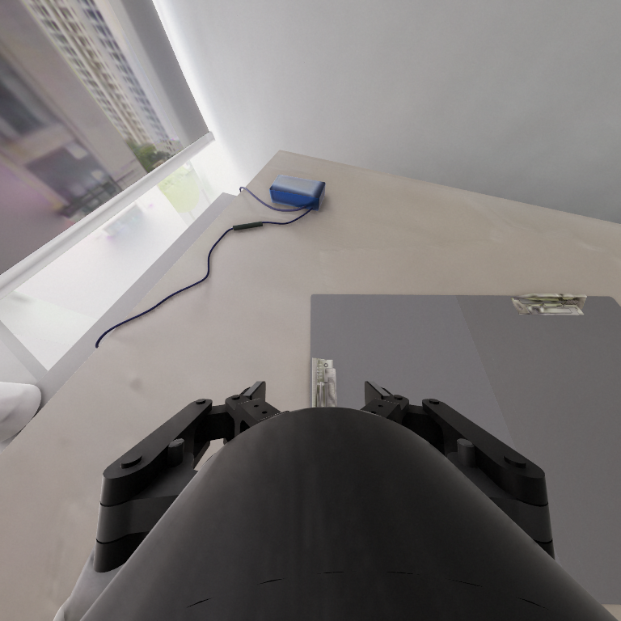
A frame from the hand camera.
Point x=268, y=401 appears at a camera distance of 22.7 cm.
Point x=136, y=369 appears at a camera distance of 24.4 cm.
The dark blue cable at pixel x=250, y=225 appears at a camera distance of 35.4 cm.
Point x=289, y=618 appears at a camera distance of 1.1 cm.
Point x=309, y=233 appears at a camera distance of 35.6 cm.
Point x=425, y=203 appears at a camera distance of 39.6 cm.
